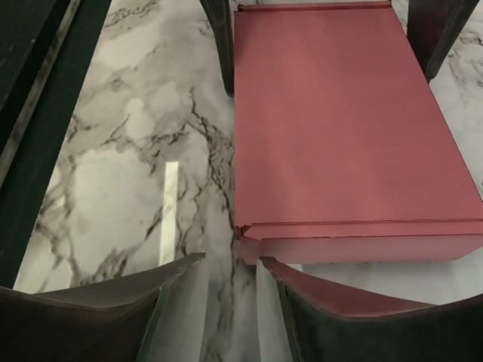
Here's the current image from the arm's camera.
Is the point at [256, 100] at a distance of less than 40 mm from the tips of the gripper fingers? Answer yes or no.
No.
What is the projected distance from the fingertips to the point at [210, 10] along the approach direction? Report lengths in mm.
About 64 mm, forward only.
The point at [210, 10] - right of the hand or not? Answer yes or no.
No.
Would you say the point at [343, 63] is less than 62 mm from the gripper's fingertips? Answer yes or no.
No.
